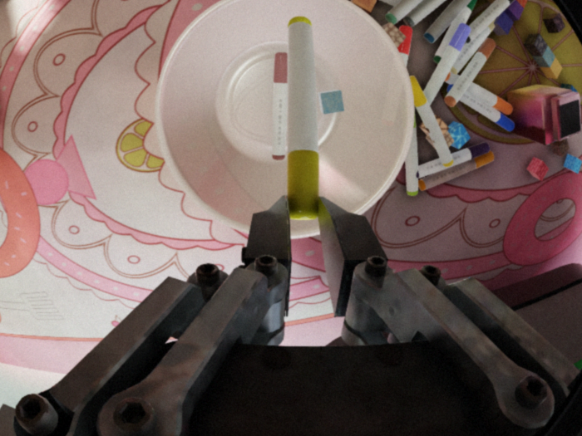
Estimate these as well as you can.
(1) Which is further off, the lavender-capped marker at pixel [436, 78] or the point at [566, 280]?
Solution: the point at [566, 280]
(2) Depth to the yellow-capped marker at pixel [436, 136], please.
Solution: 28.5 centimeters
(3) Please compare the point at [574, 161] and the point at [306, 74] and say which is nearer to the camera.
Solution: the point at [306, 74]
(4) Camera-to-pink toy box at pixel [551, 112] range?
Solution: 23.6 centimeters
